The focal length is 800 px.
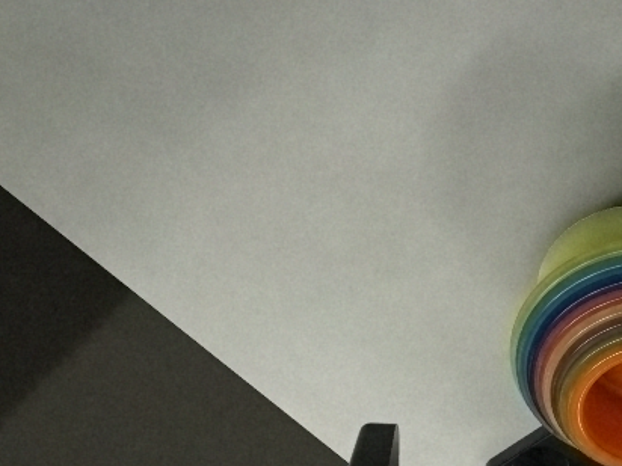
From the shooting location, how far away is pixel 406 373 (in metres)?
0.324

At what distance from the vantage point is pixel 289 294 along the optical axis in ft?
1.048

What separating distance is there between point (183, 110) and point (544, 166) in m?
0.126

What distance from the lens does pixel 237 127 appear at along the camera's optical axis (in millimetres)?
291

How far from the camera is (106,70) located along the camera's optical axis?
0.294 meters

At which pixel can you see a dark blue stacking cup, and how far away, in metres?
[588, 290], 0.226 metres

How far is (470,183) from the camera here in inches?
10.97

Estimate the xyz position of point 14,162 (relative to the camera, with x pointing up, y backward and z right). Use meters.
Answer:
(0.025, -0.320, -0.104)

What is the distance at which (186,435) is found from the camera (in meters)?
1.234

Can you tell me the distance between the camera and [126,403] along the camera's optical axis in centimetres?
123.0

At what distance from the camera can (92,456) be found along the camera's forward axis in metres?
1.299

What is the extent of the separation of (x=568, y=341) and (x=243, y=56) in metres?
0.141

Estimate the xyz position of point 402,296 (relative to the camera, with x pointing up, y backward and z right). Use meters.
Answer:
(-0.024, -0.307, 0.036)
